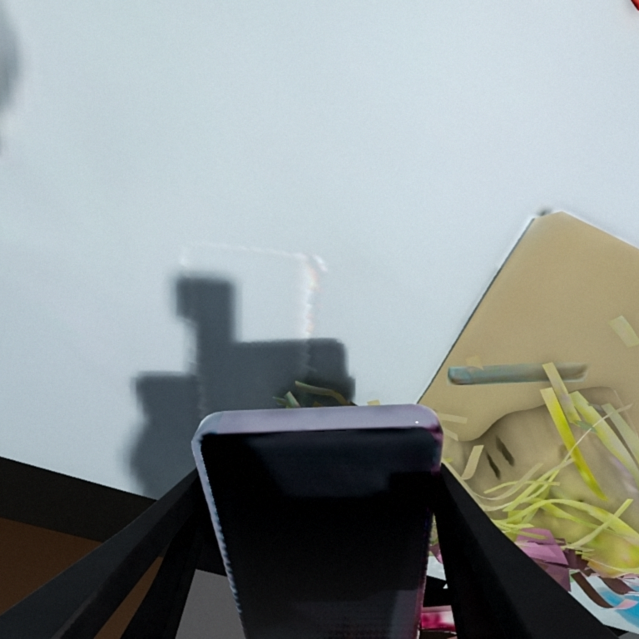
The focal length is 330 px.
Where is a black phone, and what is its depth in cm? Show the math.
Position in the image: (363, 483)
Edge pixels: (212, 521), (433, 521)
Apparent span = 433 - 212 = 221 px
Real span ≈ 7.9 cm
Distance = focal length × real span / apparent span = 330 × 7.9 / 221 = 11.8 cm
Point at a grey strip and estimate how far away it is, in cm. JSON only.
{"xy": [531, 369], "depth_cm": 20.8}
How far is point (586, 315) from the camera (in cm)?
19.1
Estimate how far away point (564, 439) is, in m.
0.201
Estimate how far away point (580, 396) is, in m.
0.206
